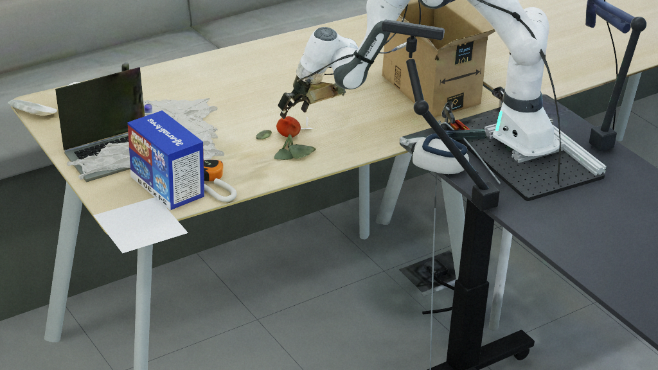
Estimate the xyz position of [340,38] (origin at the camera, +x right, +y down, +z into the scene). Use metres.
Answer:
(0.037, -0.453, 4.025)

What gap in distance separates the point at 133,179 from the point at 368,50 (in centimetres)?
83.3

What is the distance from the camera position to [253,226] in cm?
557.4

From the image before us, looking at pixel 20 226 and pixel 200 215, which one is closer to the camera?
pixel 20 226

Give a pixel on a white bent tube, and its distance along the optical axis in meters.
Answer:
(219,183), 4.014 meters

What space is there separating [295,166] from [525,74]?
780mm

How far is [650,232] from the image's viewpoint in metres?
3.750

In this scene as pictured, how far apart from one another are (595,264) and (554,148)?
0.521m

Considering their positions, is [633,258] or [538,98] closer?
[633,258]

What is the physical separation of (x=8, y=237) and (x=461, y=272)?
1711mm

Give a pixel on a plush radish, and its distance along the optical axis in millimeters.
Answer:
(287, 127), 4237 millimeters

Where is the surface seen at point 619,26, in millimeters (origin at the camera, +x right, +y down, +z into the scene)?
(890, -487, 3978)

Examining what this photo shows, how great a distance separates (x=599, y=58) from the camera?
4816 mm

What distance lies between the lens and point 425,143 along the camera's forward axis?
3943 millimetres

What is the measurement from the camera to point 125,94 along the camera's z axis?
165.26 inches

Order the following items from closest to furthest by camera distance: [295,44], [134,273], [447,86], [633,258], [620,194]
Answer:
[633,258], [620,194], [447,86], [295,44], [134,273]

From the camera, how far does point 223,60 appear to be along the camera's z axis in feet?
15.440

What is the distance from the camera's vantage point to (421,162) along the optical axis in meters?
3.953

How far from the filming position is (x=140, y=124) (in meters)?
3.931
